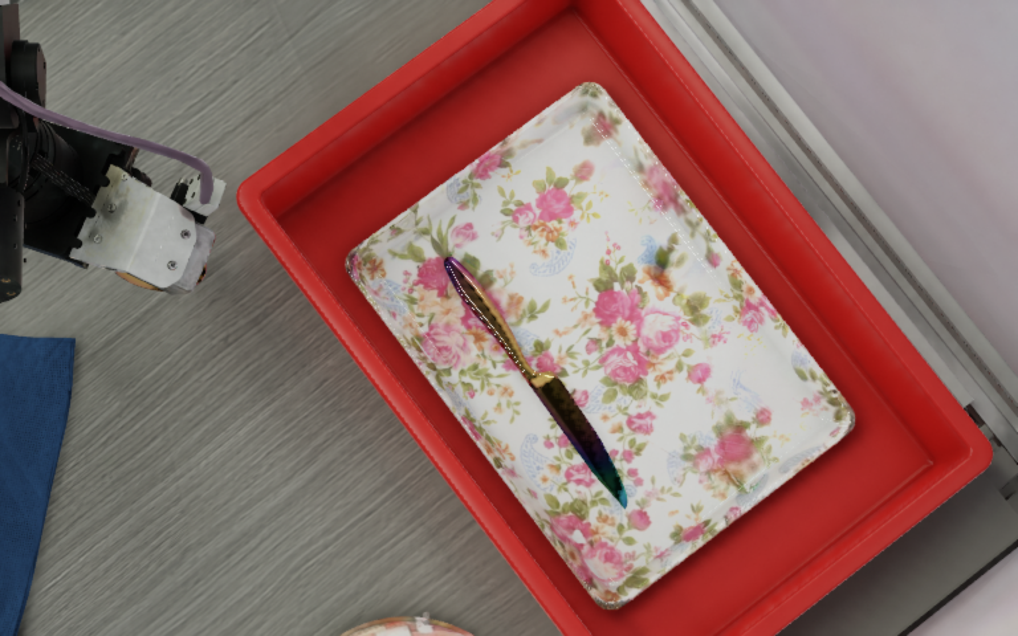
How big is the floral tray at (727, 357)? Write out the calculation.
True size ~ 29.7 cm
Opposite edges: (465, 167), (735, 520)
Size in the image = sqrt((735 - 465)**2 + (520 - 167)**2) = 444 px
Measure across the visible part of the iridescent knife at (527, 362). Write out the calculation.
True size ~ 19.7 cm
Opposite edges: (448, 257), (626, 493)
Size in the image = sqrt((626 - 448)**2 + (493 - 257)**2) = 296 px
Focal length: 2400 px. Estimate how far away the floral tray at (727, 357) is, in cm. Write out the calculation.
Depth = focal length * true size / size in the image = 2400 * 29.7 / 444 = 160.5 cm
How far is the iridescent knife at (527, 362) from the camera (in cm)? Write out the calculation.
Depth = focal length * true size / size in the image = 2400 * 19.7 / 296 = 159.7 cm
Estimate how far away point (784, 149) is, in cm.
168.1
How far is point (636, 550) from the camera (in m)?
1.588
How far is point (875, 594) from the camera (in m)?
1.598
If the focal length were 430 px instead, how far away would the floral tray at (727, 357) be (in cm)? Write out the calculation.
Depth = focal length * true size / size in the image = 430 * 29.7 / 444 = 28.8 cm
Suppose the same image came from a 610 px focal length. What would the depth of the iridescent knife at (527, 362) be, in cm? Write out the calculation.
Depth = focal length * true size / size in the image = 610 * 19.7 / 296 = 40.6 cm
